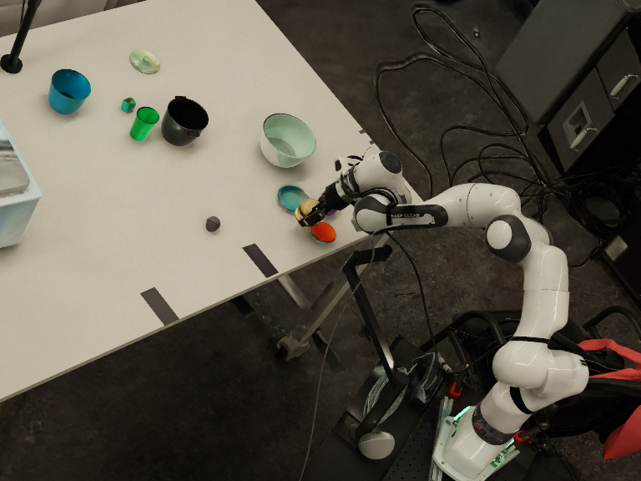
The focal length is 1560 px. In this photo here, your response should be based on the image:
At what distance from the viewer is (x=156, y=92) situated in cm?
435.4

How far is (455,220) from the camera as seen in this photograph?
3.88 m

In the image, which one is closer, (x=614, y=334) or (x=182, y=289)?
(x=182, y=289)

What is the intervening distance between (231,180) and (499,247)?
878 mm

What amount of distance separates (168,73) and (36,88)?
418 millimetres

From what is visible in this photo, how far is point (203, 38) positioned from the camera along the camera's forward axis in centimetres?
457.4

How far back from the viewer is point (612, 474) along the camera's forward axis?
532.2 centimetres

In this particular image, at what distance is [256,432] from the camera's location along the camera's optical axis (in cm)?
478.9

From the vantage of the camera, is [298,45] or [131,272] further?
[298,45]

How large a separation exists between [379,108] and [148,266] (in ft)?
7.24

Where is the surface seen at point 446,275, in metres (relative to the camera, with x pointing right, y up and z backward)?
(0.449, -0.127, -5.571)

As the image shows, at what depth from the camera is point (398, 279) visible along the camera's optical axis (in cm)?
545.8

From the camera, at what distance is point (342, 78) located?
5.99m

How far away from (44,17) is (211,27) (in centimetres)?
48.8

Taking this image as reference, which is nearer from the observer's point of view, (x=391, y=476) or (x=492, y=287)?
(x=391, y=476)

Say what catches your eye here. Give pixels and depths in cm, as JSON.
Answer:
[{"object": "pale green bowl", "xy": [278, 134], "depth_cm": 443.2}, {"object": "green cup", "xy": [142, 125], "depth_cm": 415.9}, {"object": "blue pot", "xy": [72, 93], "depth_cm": 420.0}, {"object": "pale green lid", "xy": [143, 66], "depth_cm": 438.6}, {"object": "orange disc", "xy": [318, 232], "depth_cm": 425.9}, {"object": "black cooking pot", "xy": [187, 124], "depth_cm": 431.9}]

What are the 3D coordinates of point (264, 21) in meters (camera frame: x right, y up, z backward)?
(-0.169, 0.667, -4.743)

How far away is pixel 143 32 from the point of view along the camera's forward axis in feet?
14.70
